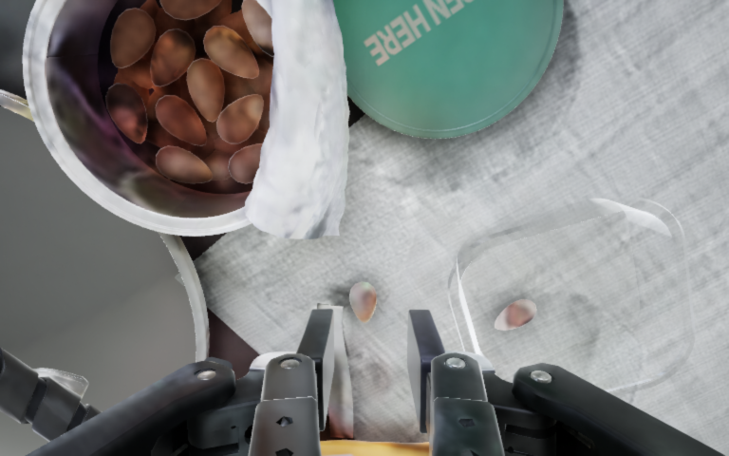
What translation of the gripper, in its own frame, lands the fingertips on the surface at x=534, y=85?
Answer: right: 2.5 inches, then up: 3.3 inches, then forward: 1.5 inches
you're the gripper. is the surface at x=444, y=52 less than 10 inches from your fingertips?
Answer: yes
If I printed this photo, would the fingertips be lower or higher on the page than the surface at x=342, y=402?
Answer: higher
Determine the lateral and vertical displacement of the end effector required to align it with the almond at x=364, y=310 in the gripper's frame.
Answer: left: 0.1 inches, then down: 0.4 inches
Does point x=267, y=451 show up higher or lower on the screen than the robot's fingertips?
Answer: lower
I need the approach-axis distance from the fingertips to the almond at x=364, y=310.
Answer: approx. 2.1 inches
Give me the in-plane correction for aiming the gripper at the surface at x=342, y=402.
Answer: left: 0.5 inches, then down: 2.4 inches
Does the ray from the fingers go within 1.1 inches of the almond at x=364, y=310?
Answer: yes
